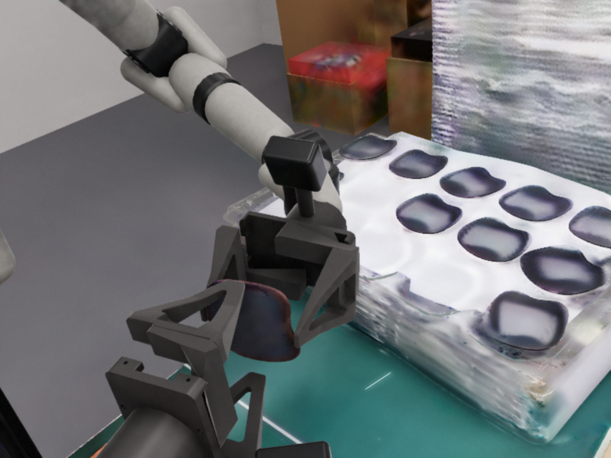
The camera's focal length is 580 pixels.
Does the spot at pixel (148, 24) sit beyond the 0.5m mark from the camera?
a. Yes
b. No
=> a.
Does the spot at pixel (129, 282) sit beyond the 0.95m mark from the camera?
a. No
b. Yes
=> b.
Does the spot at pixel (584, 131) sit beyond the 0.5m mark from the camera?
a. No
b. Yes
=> b.
